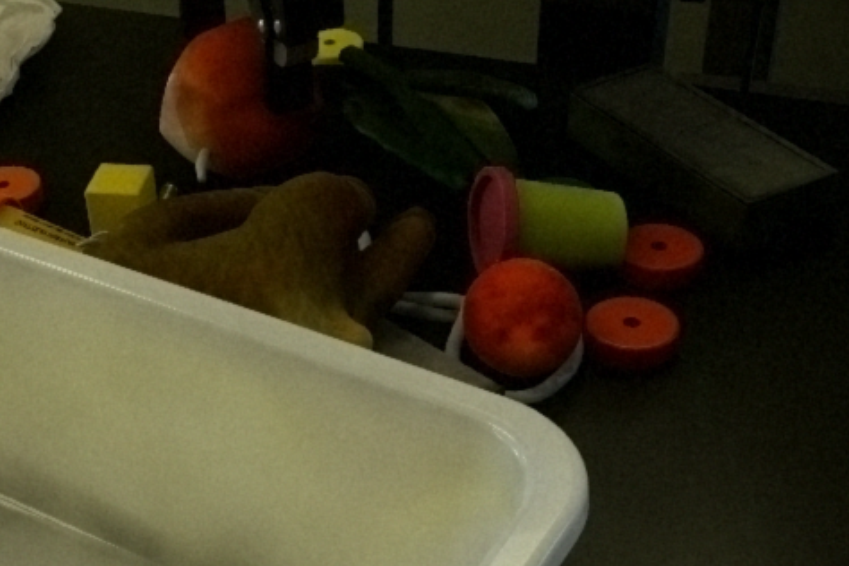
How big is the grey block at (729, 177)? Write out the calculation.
Physical span ≈ 13.2 cm
Edges: (573, 87), (816, 228)
Span in the image = √((816 − 573)² + (228 − 87)²) = 281 px
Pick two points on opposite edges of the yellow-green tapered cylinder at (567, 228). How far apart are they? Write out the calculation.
Physical span ≈ 3.5 cm
Edges: (563, 270), (573, 186)
Span in the image = √((573 − 563)² + (270 − 186)²) = 85 px
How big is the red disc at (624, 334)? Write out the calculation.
Physical span ≈ 3.5 cm
Edges: (584, 334), (678, 334)
Span in the image = 678 − 584 = 94 px
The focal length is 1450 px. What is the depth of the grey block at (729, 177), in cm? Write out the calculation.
Depth = focal length × physical span ÷ span in the image = 1450 × 13.2 ÷ 281 = 68.1 cm
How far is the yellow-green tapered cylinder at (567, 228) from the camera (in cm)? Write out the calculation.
Depth = focal length × physical span ÷ span in the image = 1450 × 3.5 ÷ 85 = 59.7 cm
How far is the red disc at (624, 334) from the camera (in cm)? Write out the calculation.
Depth = focal length × physical span ÷ span in the image = 1450 × 3.5 ÷ 94 = 54.0 cm
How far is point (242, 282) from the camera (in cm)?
51.9
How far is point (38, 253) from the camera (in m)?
0.47
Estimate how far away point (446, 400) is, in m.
0.40
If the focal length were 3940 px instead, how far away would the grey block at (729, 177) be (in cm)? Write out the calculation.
Depth = focal length × physical span ÷ span in the image = 3940 × 13.2 ÷ 281 = 185.1 cm
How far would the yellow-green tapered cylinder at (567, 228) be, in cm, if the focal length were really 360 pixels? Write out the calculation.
Depth = focal length × physical span ÷ span in the image = 360 × 3.5 ÷ 85 = 14.8 cm
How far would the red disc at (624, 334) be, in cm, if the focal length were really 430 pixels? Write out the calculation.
Depth = focal length × physical span ÷ span in the image = 430 × 3.5 ÷ 94 = 16.0 cm
